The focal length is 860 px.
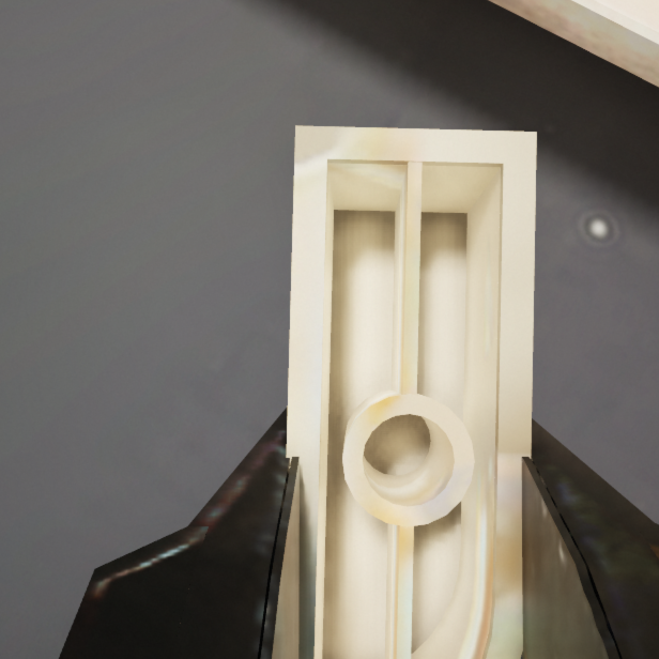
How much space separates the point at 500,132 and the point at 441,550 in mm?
46

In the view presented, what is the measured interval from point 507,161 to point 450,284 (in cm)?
2.4

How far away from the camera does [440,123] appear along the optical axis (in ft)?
0.588

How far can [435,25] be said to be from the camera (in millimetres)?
180

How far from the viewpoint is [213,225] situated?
0.180 metres

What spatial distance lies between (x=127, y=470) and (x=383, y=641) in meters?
0.098

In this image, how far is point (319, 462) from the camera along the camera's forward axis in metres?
0.072

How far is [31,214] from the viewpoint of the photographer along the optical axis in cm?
18.2

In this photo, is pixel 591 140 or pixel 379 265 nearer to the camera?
pixel 379 265

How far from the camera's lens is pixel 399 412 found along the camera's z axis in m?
0.072

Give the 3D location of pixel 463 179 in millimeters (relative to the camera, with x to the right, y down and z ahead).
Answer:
(12, -14, 79)

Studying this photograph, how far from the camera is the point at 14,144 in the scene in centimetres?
18.3

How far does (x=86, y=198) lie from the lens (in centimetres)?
18.1

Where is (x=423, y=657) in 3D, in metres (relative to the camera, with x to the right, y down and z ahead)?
(0.010, 0.034, 0.089)

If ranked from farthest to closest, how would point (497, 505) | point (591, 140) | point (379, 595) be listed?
point (591, 140)
point (379, 595)
point (497, 505)

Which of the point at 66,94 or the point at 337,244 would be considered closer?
the point at 337,244

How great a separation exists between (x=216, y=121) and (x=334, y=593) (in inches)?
4.59
